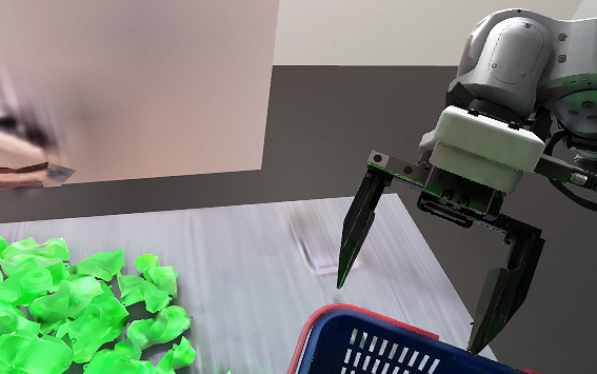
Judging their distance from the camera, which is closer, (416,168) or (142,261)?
(416,168)

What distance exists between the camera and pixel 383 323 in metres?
0.306

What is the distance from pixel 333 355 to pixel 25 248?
0.332 m

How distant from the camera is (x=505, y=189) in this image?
0.653 feet

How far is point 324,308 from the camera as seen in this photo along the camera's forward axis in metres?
0.313

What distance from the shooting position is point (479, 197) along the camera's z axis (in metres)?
0.244

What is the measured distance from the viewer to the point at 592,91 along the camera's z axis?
10.26 inches

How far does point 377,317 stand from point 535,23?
22.1cm

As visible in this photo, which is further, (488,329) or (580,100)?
(580,100)

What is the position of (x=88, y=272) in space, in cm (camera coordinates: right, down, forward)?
(-21.7, 8.8, 45.6)

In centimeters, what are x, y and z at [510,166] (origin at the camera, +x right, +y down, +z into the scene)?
(9.6, -0.9, 19.6)

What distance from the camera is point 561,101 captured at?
0.278 meters

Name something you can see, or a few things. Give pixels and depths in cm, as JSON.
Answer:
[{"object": "blue basket", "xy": [330, 354], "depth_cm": 33.6}]

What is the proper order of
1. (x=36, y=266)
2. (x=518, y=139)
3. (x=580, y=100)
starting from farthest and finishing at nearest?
(x=36, y=266), (x=580, y=100), (x=518, y=139)

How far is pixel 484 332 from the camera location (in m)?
0.247

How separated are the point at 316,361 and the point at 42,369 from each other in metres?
0.202

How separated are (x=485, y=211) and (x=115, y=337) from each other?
34.8 centimetres

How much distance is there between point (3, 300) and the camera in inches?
14.86
